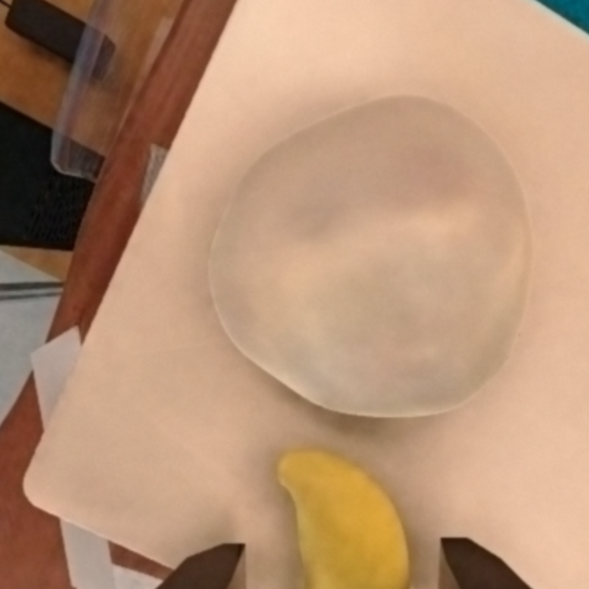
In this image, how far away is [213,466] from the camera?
99mm

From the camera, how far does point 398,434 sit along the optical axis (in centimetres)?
9.6

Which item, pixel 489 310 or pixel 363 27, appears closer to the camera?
pixel 489 310

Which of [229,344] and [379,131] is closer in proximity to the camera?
[379,131]

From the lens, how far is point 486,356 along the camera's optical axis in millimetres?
58

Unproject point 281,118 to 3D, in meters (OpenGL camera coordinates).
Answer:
(-0.002, 0.036, -0.095)

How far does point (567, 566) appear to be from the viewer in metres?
0.094

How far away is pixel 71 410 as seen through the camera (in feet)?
0.332

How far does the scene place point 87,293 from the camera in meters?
0.205

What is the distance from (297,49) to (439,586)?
12.0cm

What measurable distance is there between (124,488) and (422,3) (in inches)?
4.88

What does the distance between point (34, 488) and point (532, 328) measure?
123 mm

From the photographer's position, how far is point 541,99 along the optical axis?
9.1 centimetres

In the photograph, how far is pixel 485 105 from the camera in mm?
92

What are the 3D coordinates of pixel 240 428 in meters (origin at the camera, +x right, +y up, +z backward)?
(-0.012, -0.032, -0.099)

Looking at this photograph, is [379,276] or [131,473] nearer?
[379,276]

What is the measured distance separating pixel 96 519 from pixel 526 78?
13.8 cm

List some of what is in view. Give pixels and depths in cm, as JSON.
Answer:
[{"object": "yellow banana", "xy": [351, 550], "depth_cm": 7.6}]
